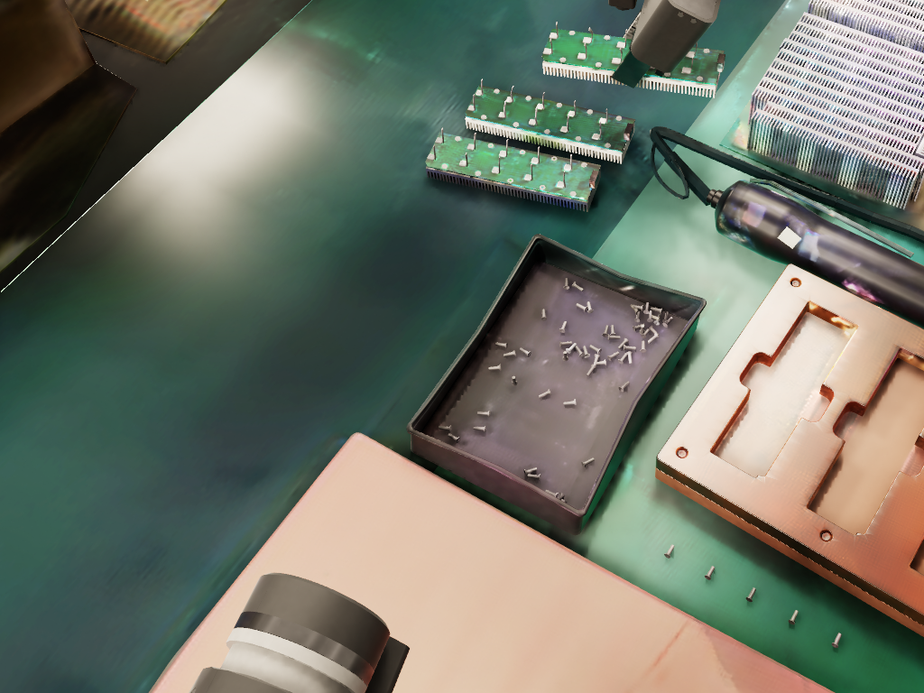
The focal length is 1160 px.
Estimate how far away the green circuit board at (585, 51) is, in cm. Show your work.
Physical size ≈ 4.8 cm
Edges: (582, 78), (589, 27)
Apparent size = sqrt((589 - 582)^2 + (78 - 27)^2) = 51 px
Depth = focal length * physical size / apparent size = 1160 * 4.8 / 51 = 109.2 cm
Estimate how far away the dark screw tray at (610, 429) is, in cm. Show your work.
Physical size ≈ 22.7 cm
Edges: (487, 490), (613, 268)
Apparent size = sqrt((613 - 487)^2 + (490 - 268)^2) = 255 px
Depth = focal length * physical size / apparent size = 1160 * 22.7 / 255 = 103.3 cm
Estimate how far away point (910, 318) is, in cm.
100.1
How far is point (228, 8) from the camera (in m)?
1.28
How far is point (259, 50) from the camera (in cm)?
124.4
